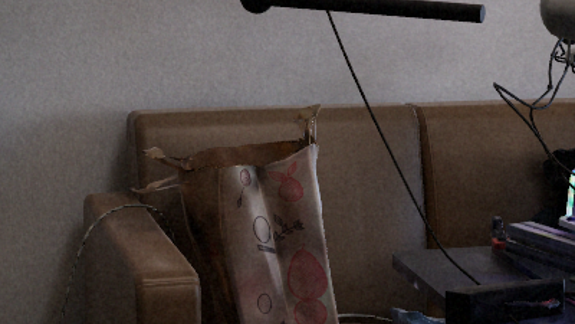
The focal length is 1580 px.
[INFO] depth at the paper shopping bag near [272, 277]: 2.83 m
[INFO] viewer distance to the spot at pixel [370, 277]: 3.19 m
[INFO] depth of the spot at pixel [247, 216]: 2.82 m
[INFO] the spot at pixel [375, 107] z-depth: 3.27 m
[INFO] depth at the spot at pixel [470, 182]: 3.25 m
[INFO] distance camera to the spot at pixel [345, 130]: 3.22 m
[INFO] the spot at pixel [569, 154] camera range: 3.15 m
